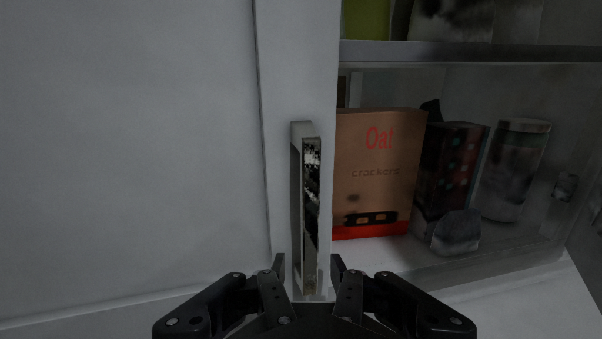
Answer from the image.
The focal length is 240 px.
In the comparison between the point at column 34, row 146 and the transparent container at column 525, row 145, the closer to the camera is the point at column 34, row 146.
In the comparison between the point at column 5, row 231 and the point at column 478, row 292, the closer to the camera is the point at column 5, row 231.
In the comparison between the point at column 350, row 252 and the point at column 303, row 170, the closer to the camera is the point at column 303, row 170.
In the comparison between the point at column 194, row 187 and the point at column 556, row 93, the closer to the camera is the point at column 194, row 187.
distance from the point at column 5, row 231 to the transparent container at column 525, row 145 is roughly 56.0 cm
